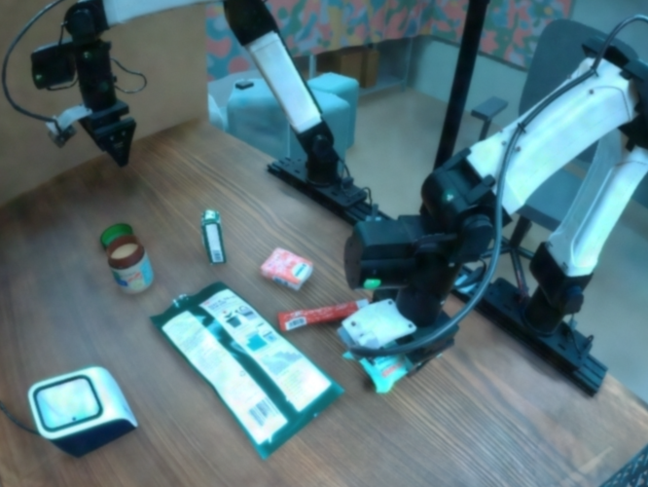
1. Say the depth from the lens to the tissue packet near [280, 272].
0.655 metres
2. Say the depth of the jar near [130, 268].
0.601 metres
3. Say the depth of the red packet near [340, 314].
0.616 metres
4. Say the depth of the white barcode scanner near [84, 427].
0.392 metres
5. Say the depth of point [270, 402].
0.492 metres
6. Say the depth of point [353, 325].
0.468 metres
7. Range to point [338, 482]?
0.435 metres
